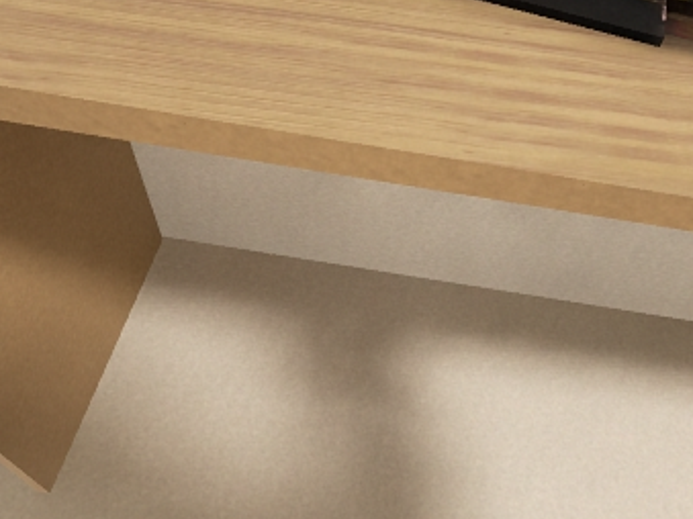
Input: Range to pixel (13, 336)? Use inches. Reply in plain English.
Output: Pixel (13, 336) lies at roughly 28.6 inches from the camera.
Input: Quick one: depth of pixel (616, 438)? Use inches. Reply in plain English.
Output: The distance between the lens and pixel (616, 438) is 36.5 inches.
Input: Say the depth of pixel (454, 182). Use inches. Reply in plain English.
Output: The range from the camera to pixel (454, 182) is 8.8 inches.
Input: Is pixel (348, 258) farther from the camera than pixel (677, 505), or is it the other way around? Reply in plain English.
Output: Out of pixel (348, 258) and pixel (677, 505), the one further from the camera is pixel (348, 258).
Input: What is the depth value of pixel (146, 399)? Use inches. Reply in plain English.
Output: Pixel (146, 399) has a depth from the camera of 37.5 inches.
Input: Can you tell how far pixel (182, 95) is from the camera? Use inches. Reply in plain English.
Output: From the viewpoint of this photo, pixel (182, 95) is 8.9 inches away.
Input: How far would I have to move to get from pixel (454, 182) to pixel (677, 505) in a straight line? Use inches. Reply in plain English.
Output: Pixel (454, 182) and pixel (677, 505) sit about 33.8 inches from each other.
